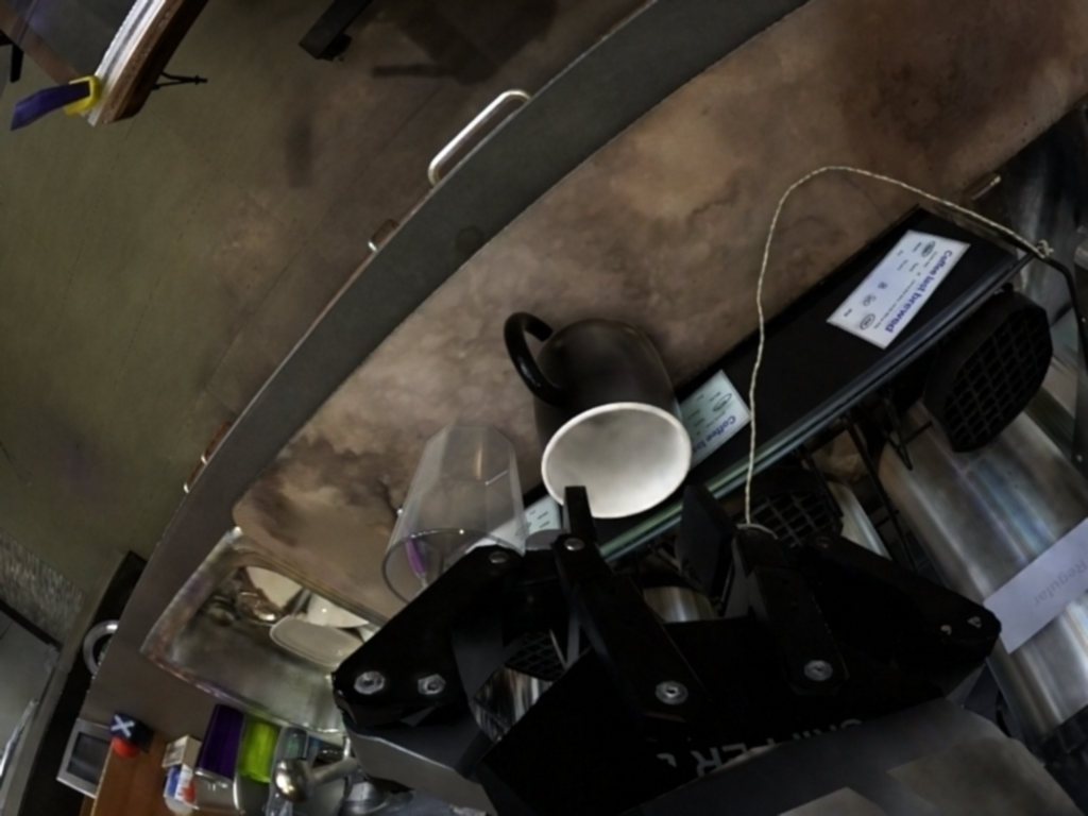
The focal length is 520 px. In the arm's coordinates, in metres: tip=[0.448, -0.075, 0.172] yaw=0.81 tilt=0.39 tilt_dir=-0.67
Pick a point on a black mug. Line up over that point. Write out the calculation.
Black mug: at (630, 462)
Where the gripper would land: (578, 296)
Gap right in the image ≈ 0.032 m
Gap up in the image ≈ -0.088 m
Image right, in the arm's axes = (cos(yaw), sin(yaw)) = (cos(0.81), sin(0.81)) = (0.689, 0.724)
Image up, in the arm's axes = (-sin(yaw), cos(yaw)) = (-0.724, 0.689)
Move = gap right * image right + gap up * image up = 0.032 * (0.689, 0.724) + (-0.088) * (-0.724, 0.689) = (0.086, -0.037) m
Target = tip + move = (0.448, -0.075) + (0.086, -0.037) = (0.534, -0.112) m
Distance to move = sqrt(0.086^2 + (-0.037)^2) = 0.094 m
Lined up before moving (within 0.02 m)? 0.094 >= 0.02, so no
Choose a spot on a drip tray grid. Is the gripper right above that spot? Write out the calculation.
Drip tray grid: at (1034, 359)
Where the gripper would land: (578, 296)
Gap right in the image ≈ 0.298 m
Gap up in the image ≈ 0.025 m, after correcting for the viewing angle (in raw pixels, the point is below the landing spot)
Image right, in the arm's axes = (cos(yaw), sin(yaw)) = (cos(0.81), sin(0.81)) = (0.689, 0.724)
Image up, in the arm's axes = (-sin(yaw), cos(yaw)) = (-0.724, 0.689)
Move = gap right * image right + gap up * image up = 0.298 * (0.689, 0.724) + 0.025 * (-0.724, 0.689) = (0.187, 0.233) m
Target = tip + move = (0.448, -0.075) + (0.187, 0.233) = (0.635, 0.158) m
Distance to move = sqrt(0.187^2 + 0.233^2) = 0.299 m
Lined up (within 0.02 m)? 0.299 >= 0.02, so no
